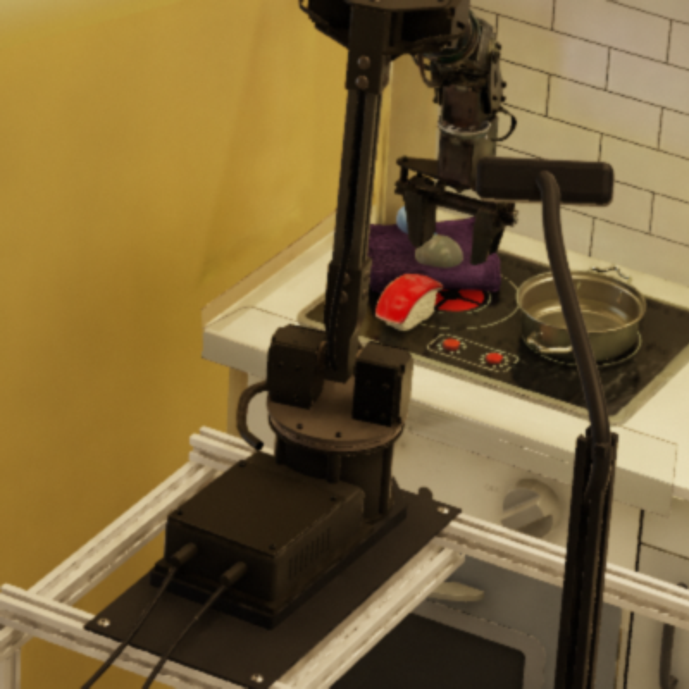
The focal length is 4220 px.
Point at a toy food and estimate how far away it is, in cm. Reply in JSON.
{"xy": [419, 298], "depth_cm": 320.2}
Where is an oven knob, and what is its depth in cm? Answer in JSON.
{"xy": [524, 514], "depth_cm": 311.0}
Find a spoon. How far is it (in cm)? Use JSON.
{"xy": [438, 252], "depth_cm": 327.4}
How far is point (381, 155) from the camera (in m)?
3.315
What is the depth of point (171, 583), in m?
2.876
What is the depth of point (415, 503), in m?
3.007
